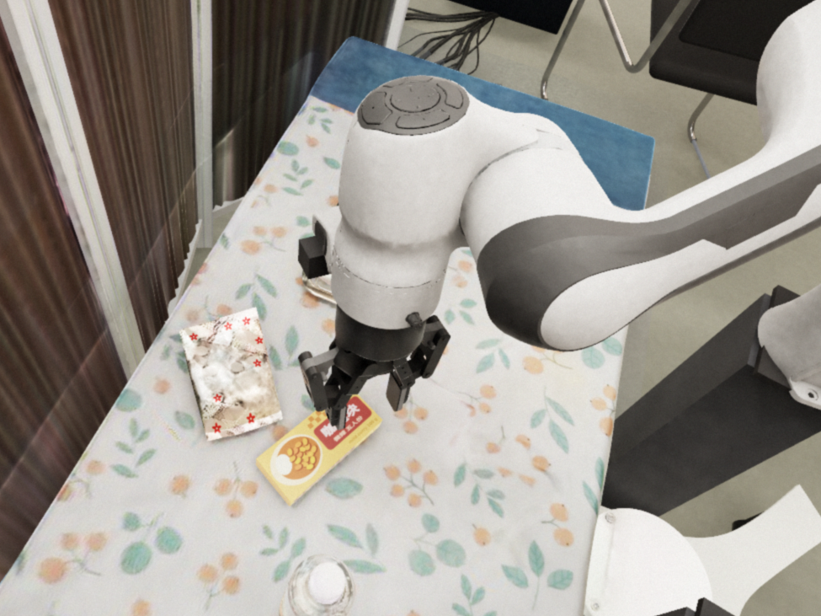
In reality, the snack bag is 0.100 metres wide.
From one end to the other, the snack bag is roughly 0.147 metres.
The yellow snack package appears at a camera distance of 0.846 metres.
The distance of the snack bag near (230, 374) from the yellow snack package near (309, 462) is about 0.145 metres.
